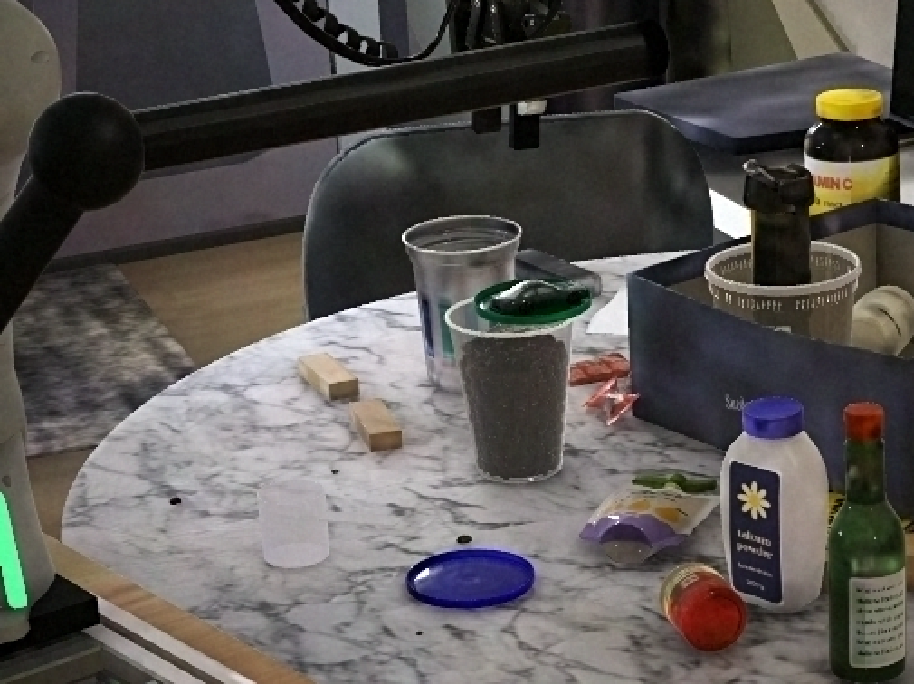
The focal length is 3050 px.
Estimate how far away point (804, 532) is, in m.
1.985
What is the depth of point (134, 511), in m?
2.231
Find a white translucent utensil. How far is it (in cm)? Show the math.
Location: (299, 523)
Endpoints: (261, 527), (372, 514)
Size in the image = √((372 - 261)² + (527 - 514)²) = 112 px
Actual size ≈ 7.8 cm
Depth = focal length · actual size / size in the image = 3050 · 7.8 / 112 = 212.4 cm
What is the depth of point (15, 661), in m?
1.792
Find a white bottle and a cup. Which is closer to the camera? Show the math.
White bottle: pixel (766, 531), depth ≈ 199.6 cm
Cup: pixel (523, 435), depth ≈ 223.1 cm
Depths: 199.6 < 223.1
Answer: white bottle
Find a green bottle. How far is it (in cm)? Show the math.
Location: (880, 648)
Endpoints: (827, 560), (906, 560)
Size in the image = 906 - 827 = 79 px
Actual size ≈ 4.9 cm
Depth = focal length · actual size / size in the image = 3050 · 4.9 / 79 = 189.2 cm
